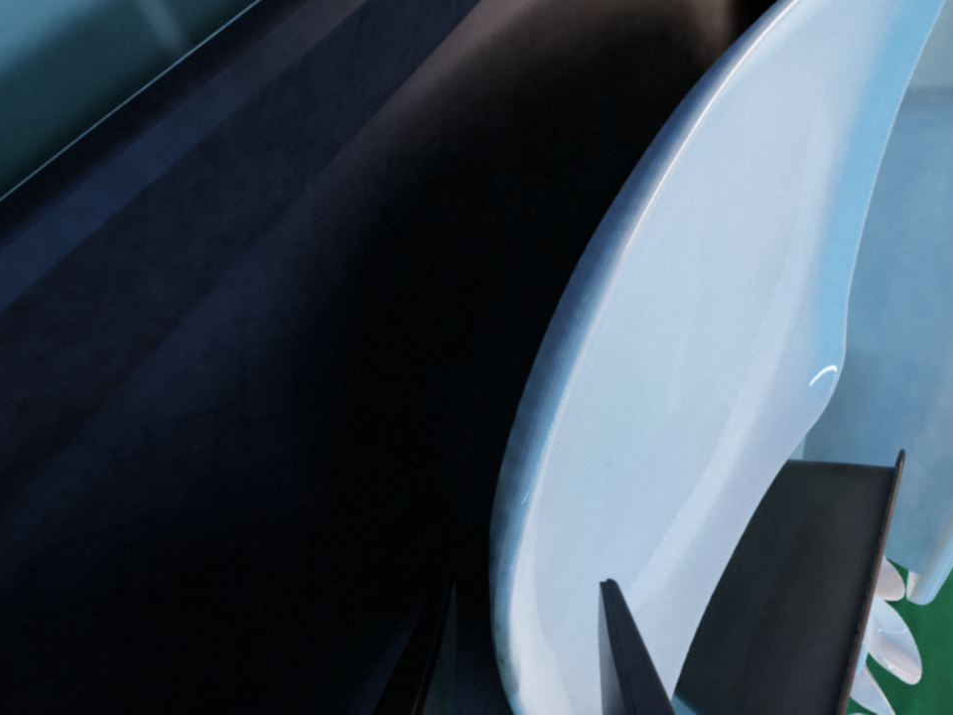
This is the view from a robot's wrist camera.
**The white square plate near (748,288) is how far from the camera?**
7.4 inches or so.

**The surface at (791,270) is how far from the camera?**
9.1 inches or so.

**The surface at (622,14) is how far from the camera?**
4.8 inches or so.

**The surface at (439,127) is how far from the camera?**
3.3 inches or so.

**Please state the horizontal and vertical adjustment that aligns the gripper's axis with the white square plate near (748,288).**
Approximately 2.9 inches to the right and 1.5 inches up.

**In the gripper's camera frame: up or down to point at the surface at (622,14)?**
Up from the camera's view.

